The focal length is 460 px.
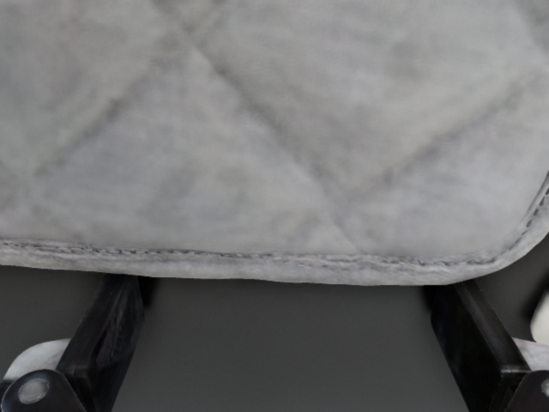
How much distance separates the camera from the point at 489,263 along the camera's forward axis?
4.62 inches

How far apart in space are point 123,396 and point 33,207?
8.4 cm

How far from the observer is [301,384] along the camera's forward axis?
15.8 cm

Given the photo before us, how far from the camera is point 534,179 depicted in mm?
106

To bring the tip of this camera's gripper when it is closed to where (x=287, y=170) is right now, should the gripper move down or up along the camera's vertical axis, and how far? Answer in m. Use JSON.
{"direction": "up", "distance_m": 0.026}

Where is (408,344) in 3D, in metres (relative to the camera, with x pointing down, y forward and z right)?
(0.044, 0.148, 0.043)

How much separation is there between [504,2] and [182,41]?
0.06 meters

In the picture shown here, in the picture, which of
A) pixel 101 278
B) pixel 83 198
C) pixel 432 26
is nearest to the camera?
pixel 432 26

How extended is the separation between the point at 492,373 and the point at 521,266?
41 mm

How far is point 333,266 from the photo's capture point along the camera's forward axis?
0.12m

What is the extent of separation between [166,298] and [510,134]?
101 mm

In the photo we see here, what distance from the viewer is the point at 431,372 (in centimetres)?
15.4

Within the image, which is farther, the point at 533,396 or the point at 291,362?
the point at 291,362

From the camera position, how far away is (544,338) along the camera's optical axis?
13.7cm

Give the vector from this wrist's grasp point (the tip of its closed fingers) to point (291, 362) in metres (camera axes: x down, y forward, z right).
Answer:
(0.033, 0.005, 0.002)

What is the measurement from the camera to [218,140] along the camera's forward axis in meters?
0.10

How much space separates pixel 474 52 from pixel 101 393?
10.8 cm

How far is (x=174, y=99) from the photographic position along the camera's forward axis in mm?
96

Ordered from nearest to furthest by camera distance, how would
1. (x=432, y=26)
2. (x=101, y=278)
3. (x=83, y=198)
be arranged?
(x=432, y=26), (x=83, y=198), (x=101, y=278)

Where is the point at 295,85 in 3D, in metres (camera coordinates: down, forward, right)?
(-0.024, 0.094, 0.004)

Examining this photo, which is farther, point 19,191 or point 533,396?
point 19,191

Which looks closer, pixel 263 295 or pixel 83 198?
pixel 83 198

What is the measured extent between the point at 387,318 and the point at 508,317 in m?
0.04

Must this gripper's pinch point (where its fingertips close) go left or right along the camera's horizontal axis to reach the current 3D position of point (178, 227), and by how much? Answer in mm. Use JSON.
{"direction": "left", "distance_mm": 27}

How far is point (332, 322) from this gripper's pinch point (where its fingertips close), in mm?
23

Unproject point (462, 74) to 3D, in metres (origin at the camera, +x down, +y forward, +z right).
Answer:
(-0.026, 0.093, 0.038)

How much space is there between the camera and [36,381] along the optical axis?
0.09 meters
